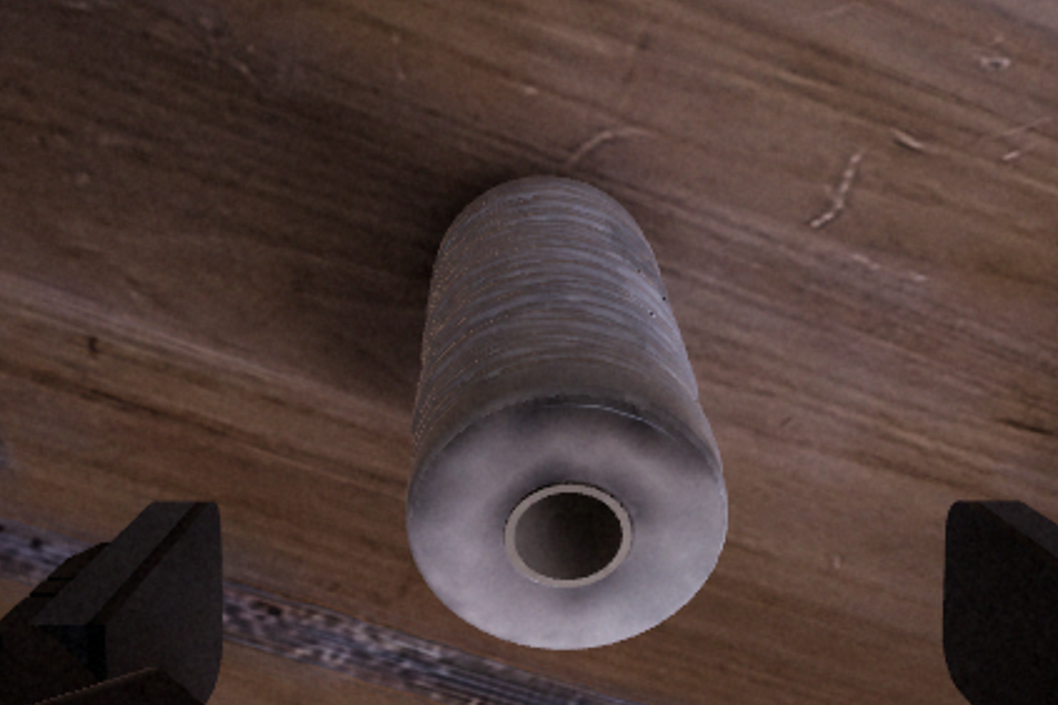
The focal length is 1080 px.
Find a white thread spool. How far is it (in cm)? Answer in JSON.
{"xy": [536, 431], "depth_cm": 16.3}
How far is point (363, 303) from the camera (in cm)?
26.5
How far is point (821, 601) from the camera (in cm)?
30.2
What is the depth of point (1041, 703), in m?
0.10
